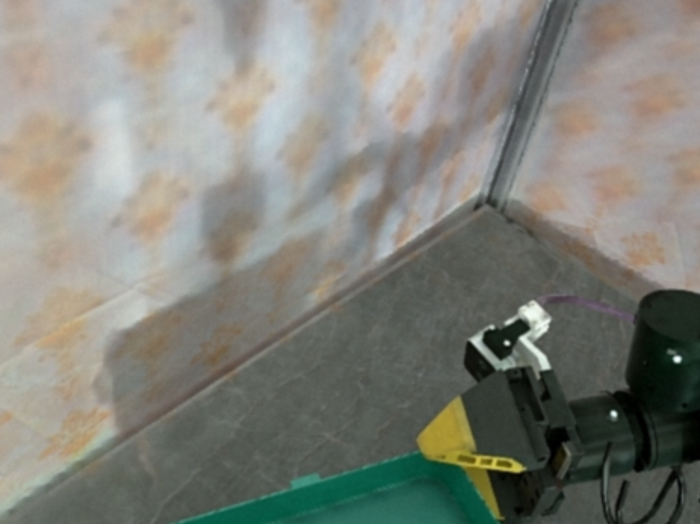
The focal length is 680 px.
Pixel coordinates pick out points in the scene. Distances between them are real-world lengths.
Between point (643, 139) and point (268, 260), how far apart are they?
0.492 metres

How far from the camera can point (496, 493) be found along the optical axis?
49.0cm

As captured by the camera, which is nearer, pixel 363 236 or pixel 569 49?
pixel 363 236

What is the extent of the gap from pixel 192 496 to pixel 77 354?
0.488 ft

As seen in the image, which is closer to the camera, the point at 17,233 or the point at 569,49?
the point at 17,233

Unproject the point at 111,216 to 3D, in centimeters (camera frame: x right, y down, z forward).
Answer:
(-15.1, -2.9, 43.9)

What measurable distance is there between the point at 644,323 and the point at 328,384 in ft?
1.031

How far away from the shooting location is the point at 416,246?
88.1 centimetres

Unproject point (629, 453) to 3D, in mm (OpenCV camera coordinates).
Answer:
(186, 128, 450)

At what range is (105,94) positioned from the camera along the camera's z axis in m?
0.385

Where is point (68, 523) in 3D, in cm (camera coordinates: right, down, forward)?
(-20.6, 19.2, 51.3)

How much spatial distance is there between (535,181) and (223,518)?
26.32 inches

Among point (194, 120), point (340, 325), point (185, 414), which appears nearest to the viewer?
point (194, 120)

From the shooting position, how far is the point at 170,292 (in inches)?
20.77

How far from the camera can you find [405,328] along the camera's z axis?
72.5 cm

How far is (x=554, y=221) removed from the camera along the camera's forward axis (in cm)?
93.7

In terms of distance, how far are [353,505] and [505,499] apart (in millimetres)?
111

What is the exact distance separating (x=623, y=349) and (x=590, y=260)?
197mm

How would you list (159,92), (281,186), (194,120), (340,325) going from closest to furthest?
(159,92)
(194,120)
(281,186)
(340,325)

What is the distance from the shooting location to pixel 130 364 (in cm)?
54.0

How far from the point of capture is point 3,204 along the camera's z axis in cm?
37.6

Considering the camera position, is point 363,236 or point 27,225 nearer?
point 27,225

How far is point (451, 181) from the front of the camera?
85.3 cm
